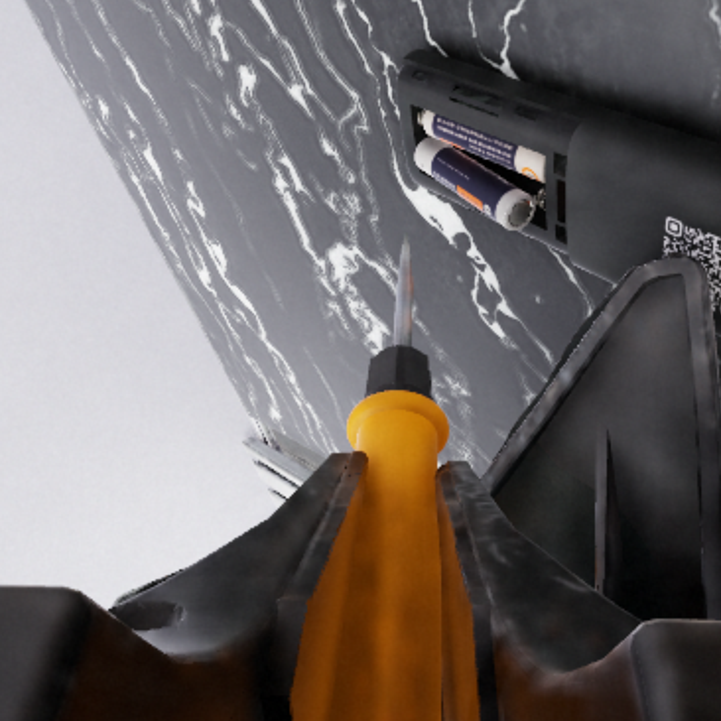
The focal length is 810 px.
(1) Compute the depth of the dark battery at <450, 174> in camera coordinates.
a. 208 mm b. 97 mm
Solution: a
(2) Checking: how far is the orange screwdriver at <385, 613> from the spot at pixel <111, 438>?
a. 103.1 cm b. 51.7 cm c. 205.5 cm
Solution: b
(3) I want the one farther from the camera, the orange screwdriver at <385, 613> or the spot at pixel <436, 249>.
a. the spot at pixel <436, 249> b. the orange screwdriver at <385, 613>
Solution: a
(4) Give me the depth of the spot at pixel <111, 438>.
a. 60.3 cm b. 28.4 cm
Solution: a
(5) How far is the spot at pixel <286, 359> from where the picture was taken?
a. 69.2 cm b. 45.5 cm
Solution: b
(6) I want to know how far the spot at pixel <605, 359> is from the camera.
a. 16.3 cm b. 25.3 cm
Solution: a
